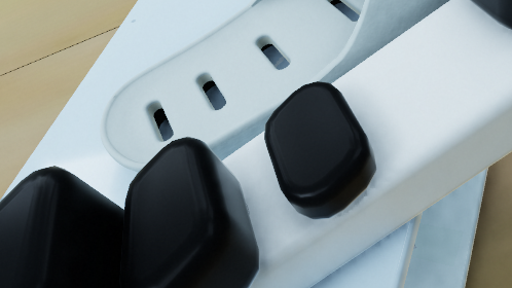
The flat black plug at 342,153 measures 3 centimetres across.
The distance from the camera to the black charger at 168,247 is 13 centimetres.
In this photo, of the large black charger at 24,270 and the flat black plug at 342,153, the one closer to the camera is the large black charger.
